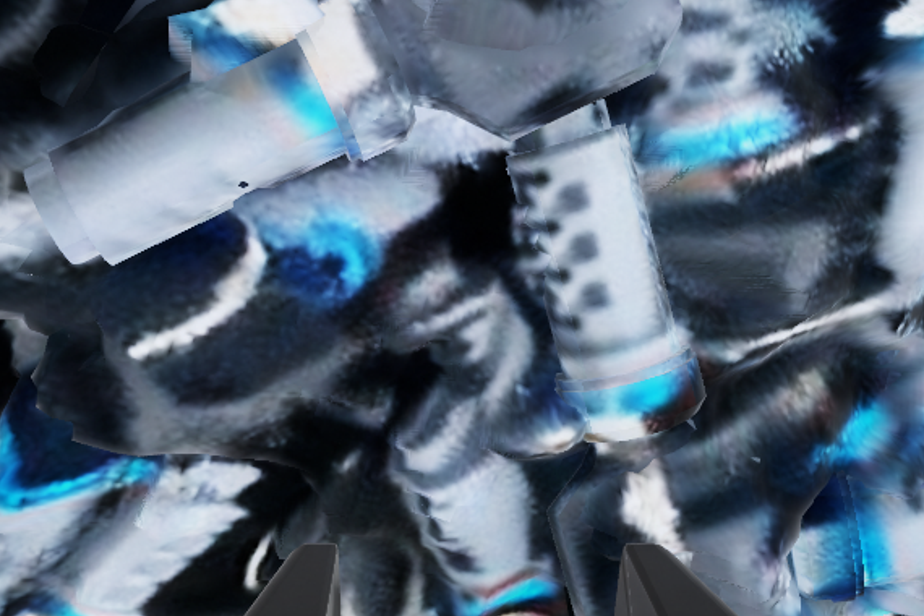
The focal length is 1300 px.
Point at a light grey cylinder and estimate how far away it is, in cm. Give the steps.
Position in the image: (555, 172)
Edge pixels: (556, 384), (698, 367)
Size in the image = √((698 − 556)² + (384 − 367)²) = 143 px
Actual size ≈ 1.5 cm
Depth = focal length × actual size ÷ size in the image = 1300 × 1.5 ÷ 143 = 13.6 cm
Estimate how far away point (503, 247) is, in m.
0.14
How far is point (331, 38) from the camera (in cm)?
11.2
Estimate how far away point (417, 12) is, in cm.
11.6
